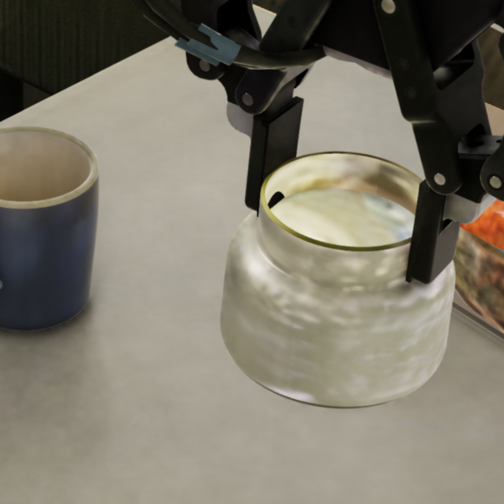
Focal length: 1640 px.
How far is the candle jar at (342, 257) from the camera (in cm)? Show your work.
Real size ≈ 9.1 cm
Endpoints: (321, 407), (357, 152)
Size in the image = sqrt((357 - 321)^2 + (407 - 152)^2) = 258 px
Depth = focal length * real size / size in the image = 1640 * 9.1 / 258 = 57.8 cm
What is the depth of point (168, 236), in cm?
74.2
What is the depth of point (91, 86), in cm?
84.9
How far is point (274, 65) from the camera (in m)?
0.507
